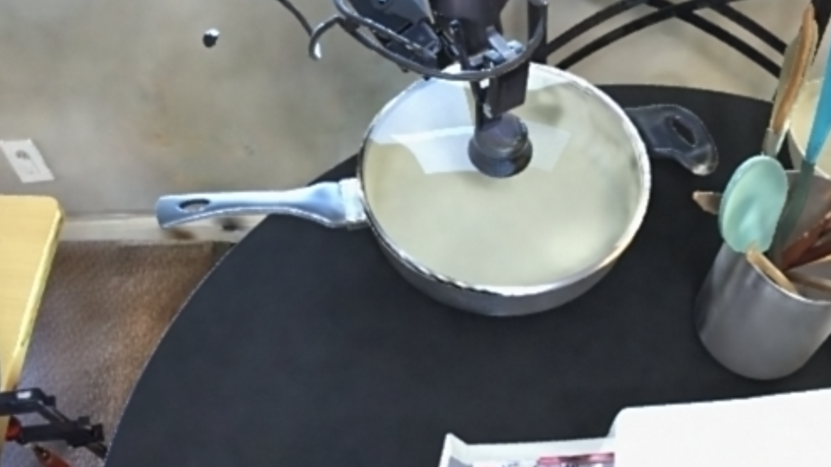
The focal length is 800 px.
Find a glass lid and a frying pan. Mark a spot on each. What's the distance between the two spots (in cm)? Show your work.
Glass lid: at (528, 231), depth: about 68.5 cm
Frying pan: at (332, 208), depth: about 72.2 cm
Gap across the image: about 17.7 cm
Depth gap = 72.2 - 68.5 = 3.7 cm
Distance = sqrt(gap across the image^2 + depth gap^2) = sqrt(17.7^2 + 3.7^2) = 18.1 cm
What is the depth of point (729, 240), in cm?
54.6
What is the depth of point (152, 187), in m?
1.508
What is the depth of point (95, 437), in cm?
72.4
